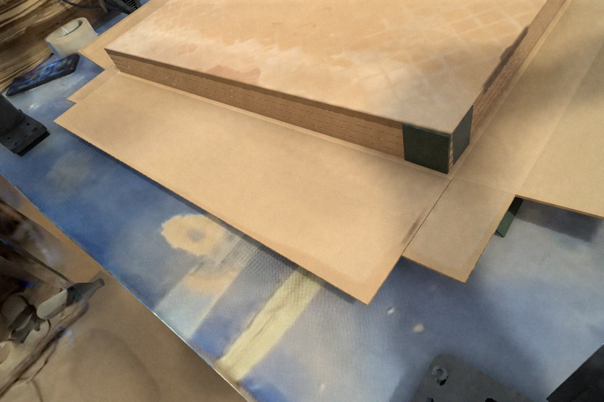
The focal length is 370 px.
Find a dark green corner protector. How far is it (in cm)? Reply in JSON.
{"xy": [433, 145], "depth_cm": 31.9}
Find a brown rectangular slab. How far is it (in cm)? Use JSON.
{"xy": [331, 114], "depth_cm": 37.9}
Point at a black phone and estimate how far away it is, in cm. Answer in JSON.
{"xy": [67, 64], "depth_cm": 84.2}
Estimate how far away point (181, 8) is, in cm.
65.5
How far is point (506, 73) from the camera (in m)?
0.360
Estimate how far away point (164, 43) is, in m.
0.580
